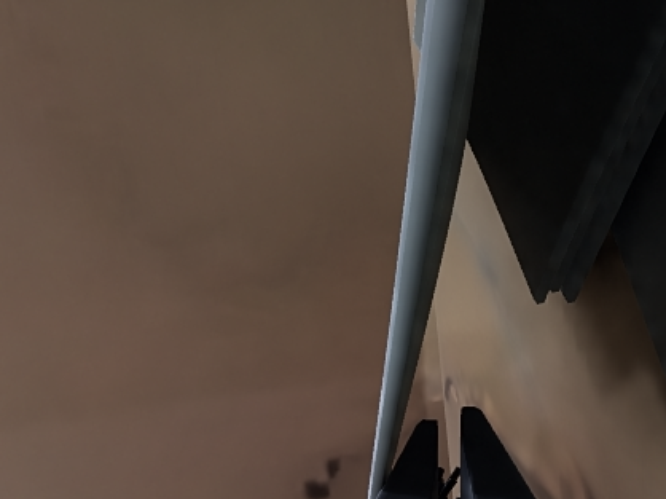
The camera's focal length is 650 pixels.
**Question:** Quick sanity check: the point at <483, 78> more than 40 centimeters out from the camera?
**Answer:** No

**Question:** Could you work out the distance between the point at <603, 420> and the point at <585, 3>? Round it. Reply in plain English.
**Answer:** The Euclidean distance from the point at <603, 420> to the point at <585, 3> measures 11 centimeters.

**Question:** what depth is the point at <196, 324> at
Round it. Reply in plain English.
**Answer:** The distance from the camera to the point at <196, 324> is 32 centimeters.

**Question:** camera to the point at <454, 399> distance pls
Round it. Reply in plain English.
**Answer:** The point at <454, 399> lies at roughly 32 centimeters from the camera.

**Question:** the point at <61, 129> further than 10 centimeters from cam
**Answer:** Yes

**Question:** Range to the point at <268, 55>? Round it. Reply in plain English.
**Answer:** From where the picture was taken, the point at <268, 55> is about 30 centimeters away.

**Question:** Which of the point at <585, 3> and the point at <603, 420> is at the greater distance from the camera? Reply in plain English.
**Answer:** Checking the point at <585, 3> against the point at <603, 420>, the farther from the camera turns out to be the point at <603, 420>.

